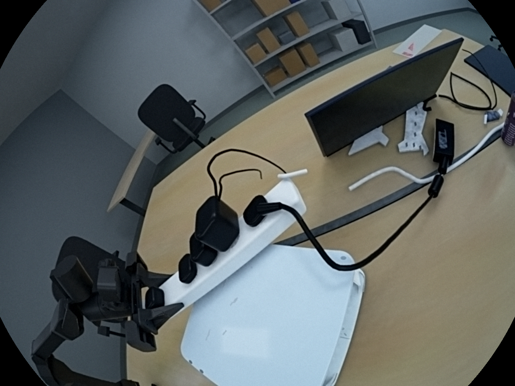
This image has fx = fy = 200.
**Width of the large black charger at x=212, y=230 please. Answer in cm.**
6.5

**Could you estimate how far the angled black plug at x=251, y=215 is from the camera (cm)?**
25.7

**depth of the black power adapter at x=441, y=132
Answer in cm.**
28.6

**Please report the distance between the lens and the black screen at x=404, y=81. Answer in cm.**
24.9

**How far into the scene is the large black charger at x=212, y=230, counting from the camera (cm)?**
23.2

